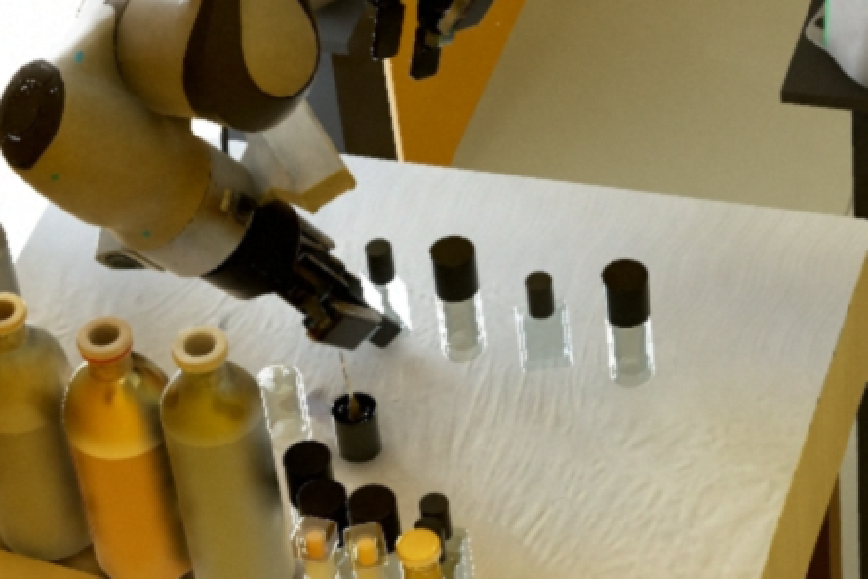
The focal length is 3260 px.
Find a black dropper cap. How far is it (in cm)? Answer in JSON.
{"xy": [361, 408], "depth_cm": 223.3}
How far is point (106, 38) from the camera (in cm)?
211.1
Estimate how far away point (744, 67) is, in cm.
382.0
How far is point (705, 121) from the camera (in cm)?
375.3
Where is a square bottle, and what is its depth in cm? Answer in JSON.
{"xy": [379, 297], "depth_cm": 229.0}
